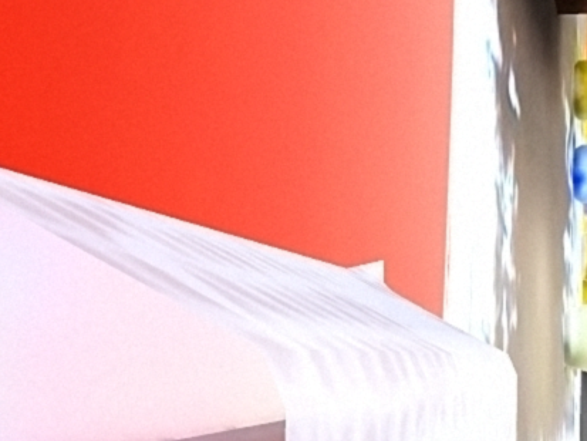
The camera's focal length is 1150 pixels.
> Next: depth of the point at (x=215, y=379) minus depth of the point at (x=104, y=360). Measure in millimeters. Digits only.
42
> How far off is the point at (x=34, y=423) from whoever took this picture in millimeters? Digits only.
153
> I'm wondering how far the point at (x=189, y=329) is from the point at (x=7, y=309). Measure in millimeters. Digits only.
59
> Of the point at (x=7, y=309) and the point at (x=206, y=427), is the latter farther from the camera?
yes
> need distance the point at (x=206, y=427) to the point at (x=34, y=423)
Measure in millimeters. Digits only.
61
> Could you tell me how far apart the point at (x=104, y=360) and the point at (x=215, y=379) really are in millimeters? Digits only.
45
